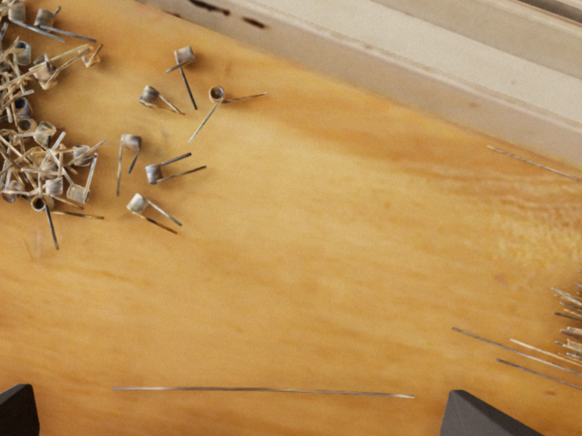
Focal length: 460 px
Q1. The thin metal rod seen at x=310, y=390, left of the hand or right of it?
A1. right

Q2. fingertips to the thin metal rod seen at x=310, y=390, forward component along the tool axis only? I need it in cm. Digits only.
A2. 1.6

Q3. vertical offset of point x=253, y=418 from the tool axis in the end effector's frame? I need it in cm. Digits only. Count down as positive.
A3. 1.7

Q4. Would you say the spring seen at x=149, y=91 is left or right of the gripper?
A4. left

